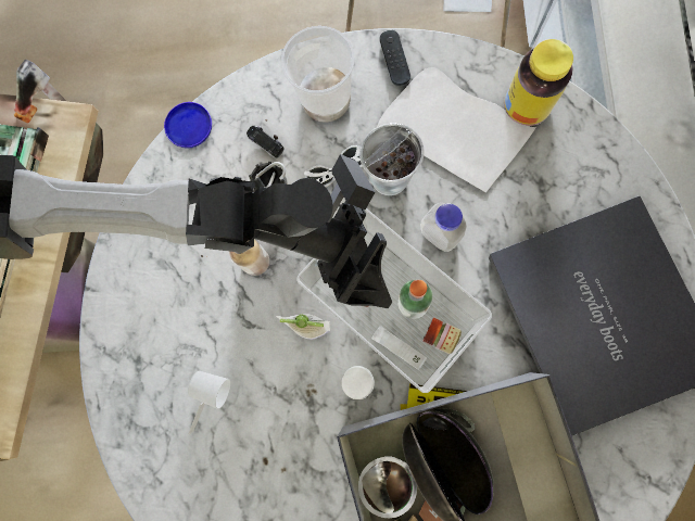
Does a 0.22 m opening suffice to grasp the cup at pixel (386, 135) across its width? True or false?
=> true
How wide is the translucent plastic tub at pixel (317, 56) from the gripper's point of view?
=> 0.106 m
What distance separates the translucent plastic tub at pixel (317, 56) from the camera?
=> 1.012 m
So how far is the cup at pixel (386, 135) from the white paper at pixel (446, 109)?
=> 0.187 m
